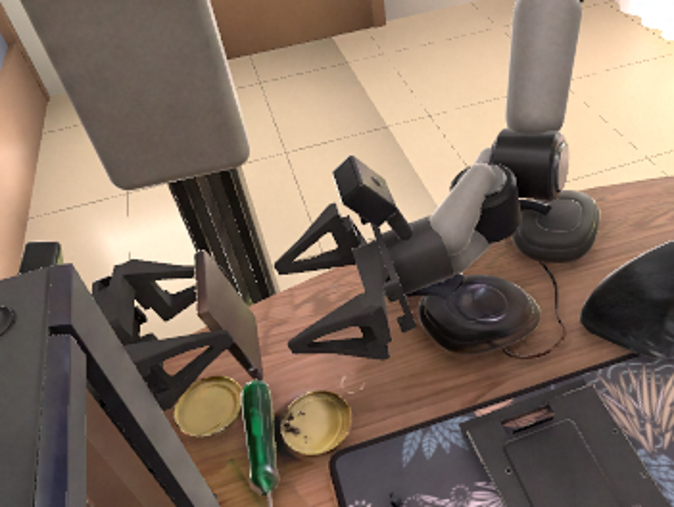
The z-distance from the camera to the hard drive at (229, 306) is 53 cm.
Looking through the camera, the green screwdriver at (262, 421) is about 61 cm away.
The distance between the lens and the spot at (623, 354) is 62 cm.
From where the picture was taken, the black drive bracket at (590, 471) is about 52 cm away.
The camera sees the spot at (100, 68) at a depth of 66 cm.
